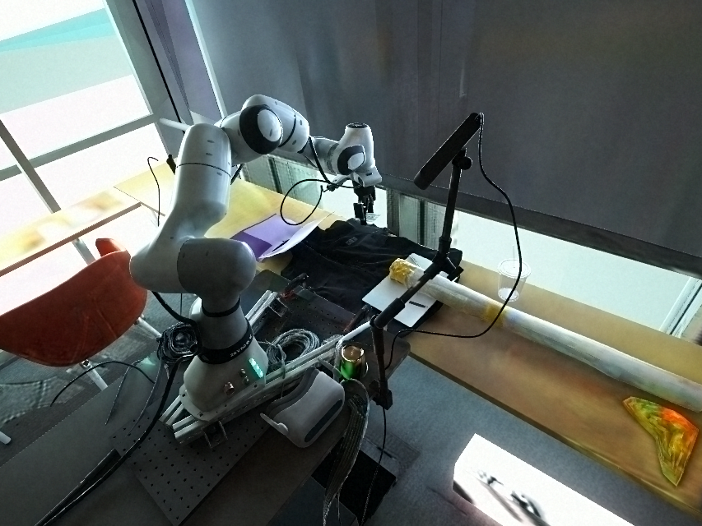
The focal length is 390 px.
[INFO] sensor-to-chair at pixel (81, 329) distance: 174.9 cm
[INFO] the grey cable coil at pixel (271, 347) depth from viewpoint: 103.2 cm
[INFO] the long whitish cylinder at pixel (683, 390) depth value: 91.5 cm
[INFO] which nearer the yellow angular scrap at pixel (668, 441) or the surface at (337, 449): the yellow angular scrap at pixel (668, 441)
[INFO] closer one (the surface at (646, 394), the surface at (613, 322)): the surface at (646, 394)
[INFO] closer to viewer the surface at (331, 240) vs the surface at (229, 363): the surface at (229, 363)
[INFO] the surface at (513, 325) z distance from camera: 110.8 cm
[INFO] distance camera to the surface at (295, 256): 149.0 cm
